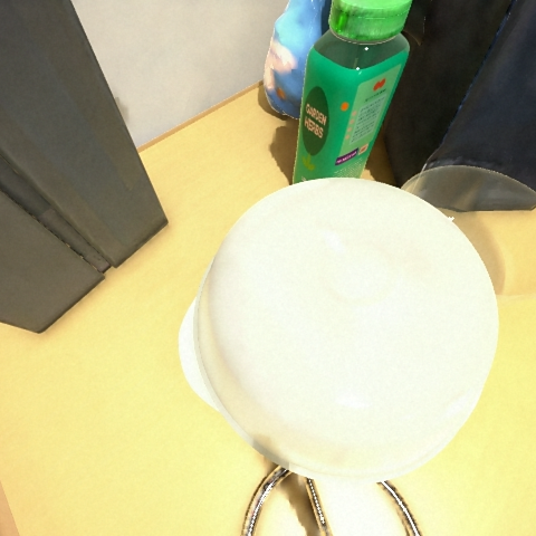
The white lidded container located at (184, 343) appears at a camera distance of 8.1 in.
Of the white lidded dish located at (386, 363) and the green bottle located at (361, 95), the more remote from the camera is the green bottle.
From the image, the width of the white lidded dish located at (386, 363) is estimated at 6.0 in.
